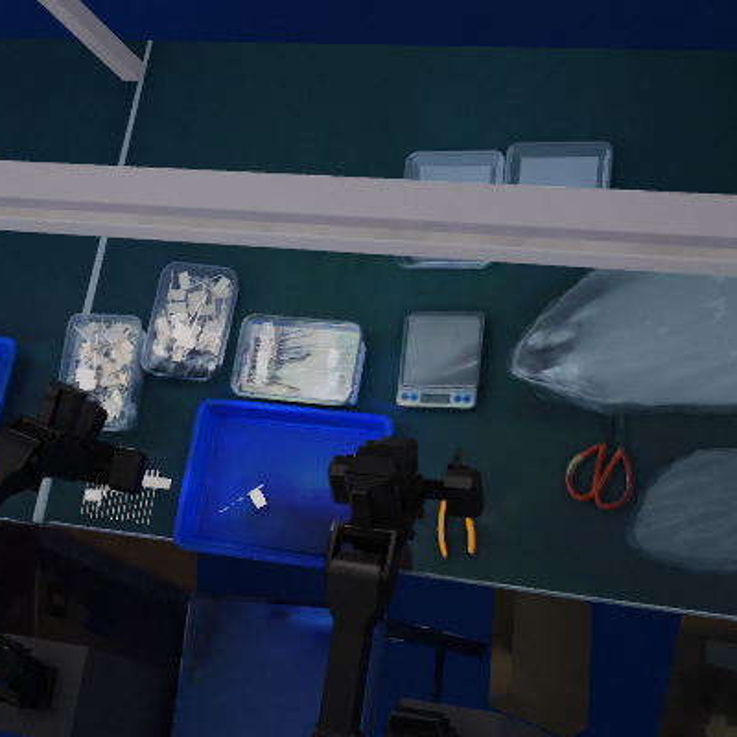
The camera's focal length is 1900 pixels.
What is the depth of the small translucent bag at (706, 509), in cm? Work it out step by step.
Actual span ≈ 16.4 cm
Edges: (701, 572), (711, 447)
Span in the image = √((711 - 701)² + (572 - 447)²) = 125 px
Depth = focal length × actual span / span in the image = 1900 × 16.4 / 125 = 249.3 cm
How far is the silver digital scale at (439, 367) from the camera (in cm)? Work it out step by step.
Actual span ≈ 13.7 cm
Edges: (435, 407), (445, 311)
Span in the image = √((445 - 435)² + (407 - 311)²) = 97 px
Depth = focal length × actual span / span in the image = 1900 × 13.7 / 97 = 268.4 cm
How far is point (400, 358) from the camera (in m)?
2.679
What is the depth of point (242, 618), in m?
2.964
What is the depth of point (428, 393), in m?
2.648
